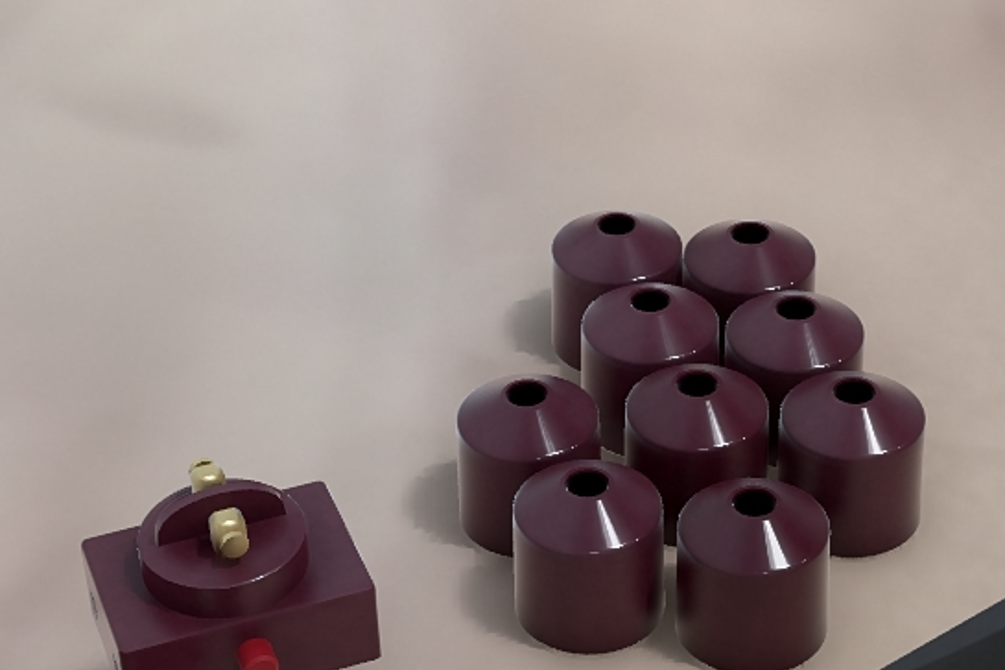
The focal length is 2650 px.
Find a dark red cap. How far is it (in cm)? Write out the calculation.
Position in the image: (852, 475)
Edge pixels: (845, 557), (854, 371)
Size in pixels = sqrt((854 - 845)**2 + (557 - 371)**2) = 186 px
Physical size ~ 3.8 cm
Depth = focal length * physical size / size in pixels = 2650 * 3.8 / 186 = 54.1 cm
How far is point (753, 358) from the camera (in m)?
0.557
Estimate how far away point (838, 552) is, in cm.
54.4
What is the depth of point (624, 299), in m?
0.567
